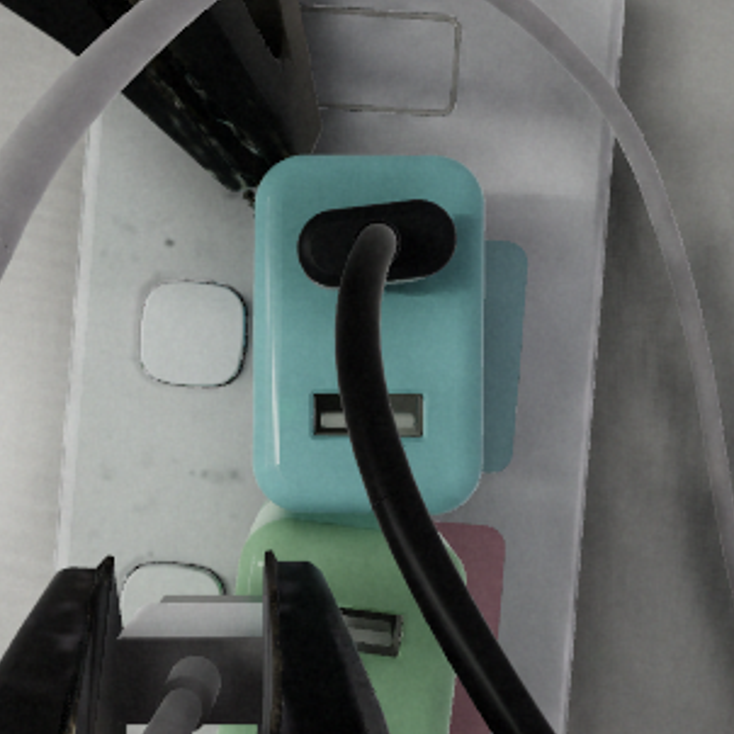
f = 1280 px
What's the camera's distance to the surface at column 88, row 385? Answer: 187 mm
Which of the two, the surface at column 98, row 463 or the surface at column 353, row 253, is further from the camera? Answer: the surface at column 98, row 463
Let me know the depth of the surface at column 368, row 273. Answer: 105 mm
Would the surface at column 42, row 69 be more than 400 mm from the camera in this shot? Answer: no
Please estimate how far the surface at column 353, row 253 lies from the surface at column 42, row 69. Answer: 126 mm
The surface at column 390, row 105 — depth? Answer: 190 mm
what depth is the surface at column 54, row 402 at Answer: 215 mm
